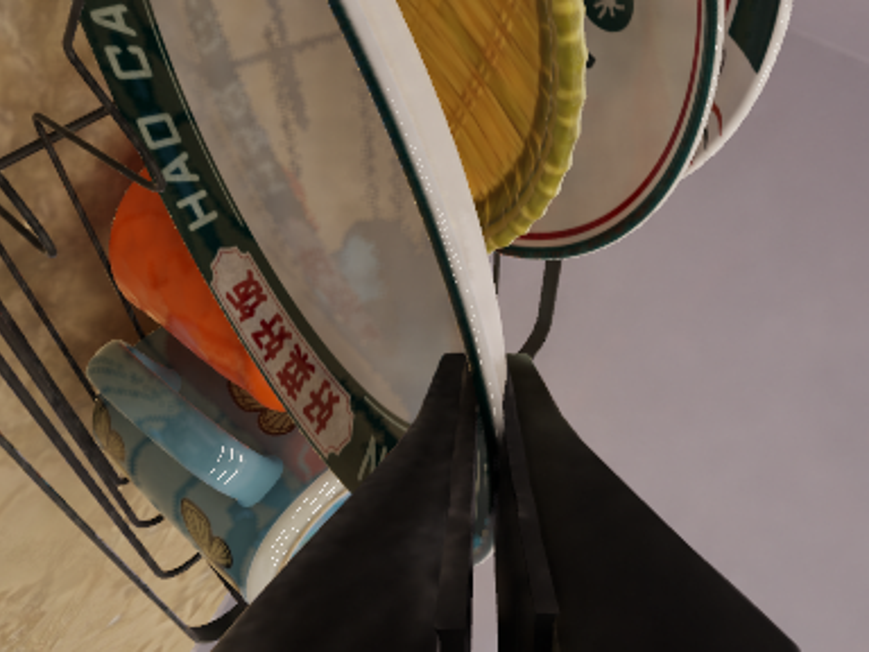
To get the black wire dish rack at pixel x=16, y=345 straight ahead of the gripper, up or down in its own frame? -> Down
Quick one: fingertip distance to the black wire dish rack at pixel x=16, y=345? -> Around 20.2 centimeters
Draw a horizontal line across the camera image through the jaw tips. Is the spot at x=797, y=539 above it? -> No
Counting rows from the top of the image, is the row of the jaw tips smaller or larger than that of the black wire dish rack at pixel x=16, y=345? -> Larger
